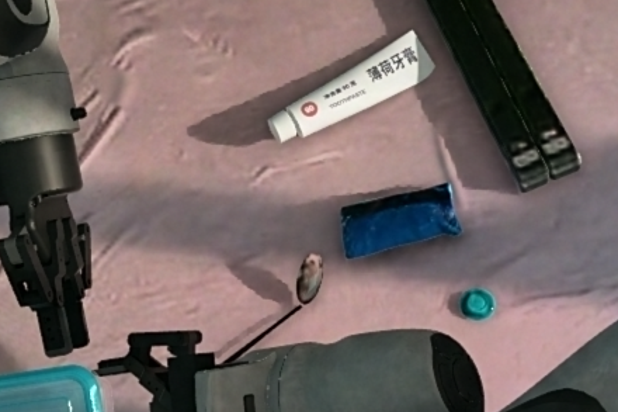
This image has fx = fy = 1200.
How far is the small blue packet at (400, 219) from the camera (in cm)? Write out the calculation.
Real span ≈ 10.7 cm
Edges: (341, 233), (453, 208)
Span in pixels = √((453 - 341)² + (233 - 208)²) = 115 px
Distance = focal length × real span / span in pixels = 1200 × 10.7 / 115 = 111.7 cm
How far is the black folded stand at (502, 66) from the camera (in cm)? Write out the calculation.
Real span ≈ 6.3 cm
Edges: (466, 85), (524, 56)
Span in pixels = √((524 - 466)² + (85 - 56)²) = 65 px
Distance = focal length × real span / span in pixels = 1200 × 6.3 / 65 = 116.3 cm
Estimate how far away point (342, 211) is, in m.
1.128
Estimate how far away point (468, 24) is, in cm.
120.0
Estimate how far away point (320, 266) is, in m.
1.096
